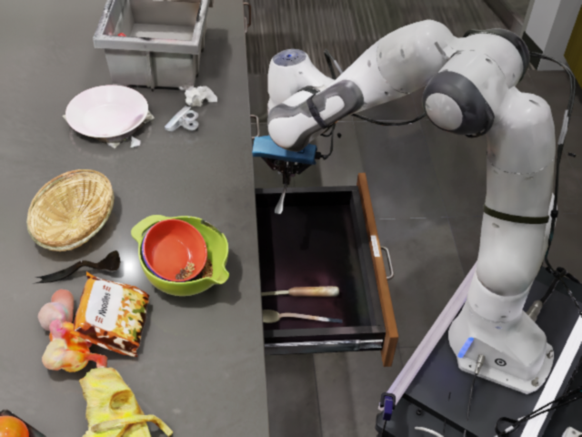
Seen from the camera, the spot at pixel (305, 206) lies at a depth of two hundred two centimetres.
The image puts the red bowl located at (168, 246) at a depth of one hundred sixty-eight centimetres.
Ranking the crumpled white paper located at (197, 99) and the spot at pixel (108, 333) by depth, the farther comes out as the crumpled white paper located at (197, 99).
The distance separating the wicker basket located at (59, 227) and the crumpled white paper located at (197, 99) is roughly fifty-four centimetres.
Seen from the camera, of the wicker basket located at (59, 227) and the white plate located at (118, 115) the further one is the white plate.
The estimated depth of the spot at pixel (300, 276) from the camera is one hundred eighty-six centimetres.
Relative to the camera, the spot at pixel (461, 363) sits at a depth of one hundred sixty-two centimetres.
